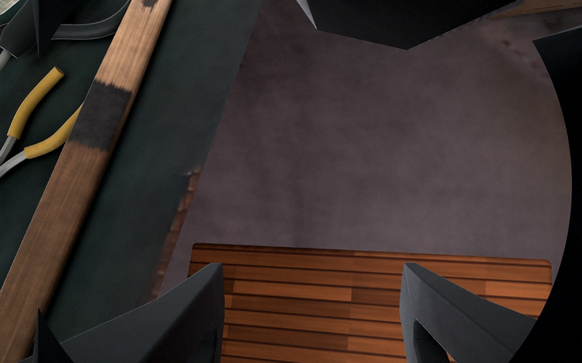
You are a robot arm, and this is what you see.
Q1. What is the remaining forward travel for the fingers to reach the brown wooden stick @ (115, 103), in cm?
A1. 21.4

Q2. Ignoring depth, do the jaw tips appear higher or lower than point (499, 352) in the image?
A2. Higher

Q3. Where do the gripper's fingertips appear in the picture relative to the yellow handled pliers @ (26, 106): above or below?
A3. Below

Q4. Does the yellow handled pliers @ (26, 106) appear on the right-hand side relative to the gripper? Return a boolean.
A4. False

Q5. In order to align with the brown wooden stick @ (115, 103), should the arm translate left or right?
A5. left

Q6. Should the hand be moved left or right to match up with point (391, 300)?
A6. right

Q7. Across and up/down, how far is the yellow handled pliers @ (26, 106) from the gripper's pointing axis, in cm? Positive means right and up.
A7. [-17.6, -2.7]

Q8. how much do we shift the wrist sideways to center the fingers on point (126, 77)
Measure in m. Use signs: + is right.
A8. -0.106

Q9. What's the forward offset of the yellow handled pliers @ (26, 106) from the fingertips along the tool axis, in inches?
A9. 9.3

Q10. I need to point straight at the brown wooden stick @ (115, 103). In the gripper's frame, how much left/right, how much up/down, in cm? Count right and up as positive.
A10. [-11.1, -1.9]

